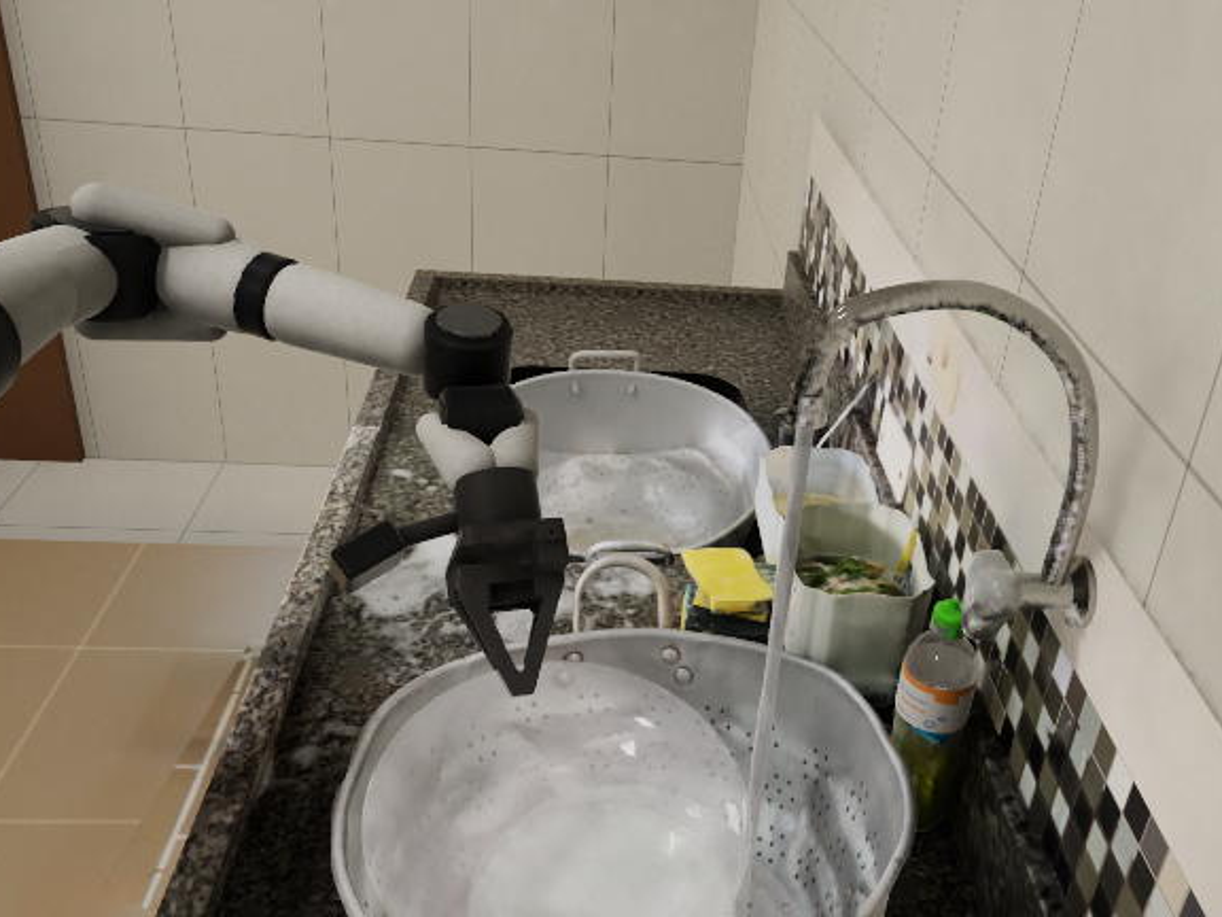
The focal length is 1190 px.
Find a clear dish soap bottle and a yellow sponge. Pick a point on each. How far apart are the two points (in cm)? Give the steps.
Clear dish soap bottle: at (928, 665), depth ≈ 94.7 cm
Yellow sponge: at (730, 589), depth ≈ 121.8 cm
Offset in the image plane ≈ 15.7 cm
Depth offset = 121.8 − 94.7 = 27.1 cm
Total distance = √(offset in the image plane² + depth offset²) = √(15.7² + 27.1²) = 31.3 cm
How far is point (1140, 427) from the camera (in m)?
0.79
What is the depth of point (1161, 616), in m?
0.75
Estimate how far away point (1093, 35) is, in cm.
88.2
